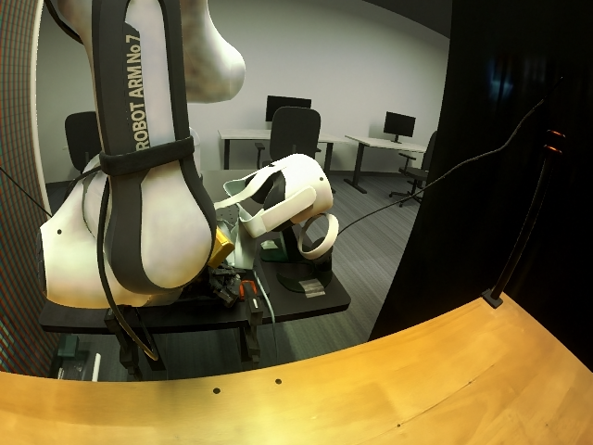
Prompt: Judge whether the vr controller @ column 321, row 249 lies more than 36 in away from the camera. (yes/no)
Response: No

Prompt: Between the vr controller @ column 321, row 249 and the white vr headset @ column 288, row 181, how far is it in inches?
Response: 5.1

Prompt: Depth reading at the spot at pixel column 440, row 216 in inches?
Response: 28.0

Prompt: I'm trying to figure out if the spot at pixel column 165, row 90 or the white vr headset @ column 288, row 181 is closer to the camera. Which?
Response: spot at pixel column 165, row 90

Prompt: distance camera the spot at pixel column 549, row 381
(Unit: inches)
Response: 10.5

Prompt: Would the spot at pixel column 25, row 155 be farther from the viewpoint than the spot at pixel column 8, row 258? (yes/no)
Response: Yes

